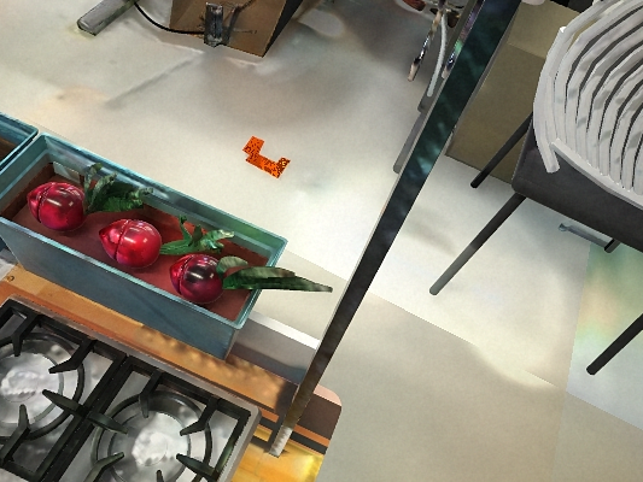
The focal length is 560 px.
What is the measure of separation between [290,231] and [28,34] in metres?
1.02

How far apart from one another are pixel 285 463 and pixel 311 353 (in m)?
0.12

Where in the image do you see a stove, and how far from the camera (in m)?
(120, 369), 0.565 m

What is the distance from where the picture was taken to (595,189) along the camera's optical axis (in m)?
1.10

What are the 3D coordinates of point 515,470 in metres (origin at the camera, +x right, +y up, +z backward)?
(0.420, -0.497, -1.215)

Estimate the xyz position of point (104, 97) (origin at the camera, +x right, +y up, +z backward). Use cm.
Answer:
(-61.9, 41.1, -159.5)

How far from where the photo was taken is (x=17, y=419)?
527mm

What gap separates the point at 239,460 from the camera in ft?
1.83

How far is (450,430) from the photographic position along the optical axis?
1.24 metres

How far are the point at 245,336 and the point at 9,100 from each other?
1301mm

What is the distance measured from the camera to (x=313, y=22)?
2026 millimetres

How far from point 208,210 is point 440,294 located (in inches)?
40.22

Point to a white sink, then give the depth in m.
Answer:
(6,257), 0.634 m

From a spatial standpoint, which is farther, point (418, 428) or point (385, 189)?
point (385, 189)

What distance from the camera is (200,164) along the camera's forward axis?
5.007 feet

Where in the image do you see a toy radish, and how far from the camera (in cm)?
(121, 236), 49.0 cm

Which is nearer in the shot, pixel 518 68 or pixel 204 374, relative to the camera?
pixel 204 374

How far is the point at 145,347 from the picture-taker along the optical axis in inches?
23.90

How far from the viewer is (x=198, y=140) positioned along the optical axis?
1.57 m
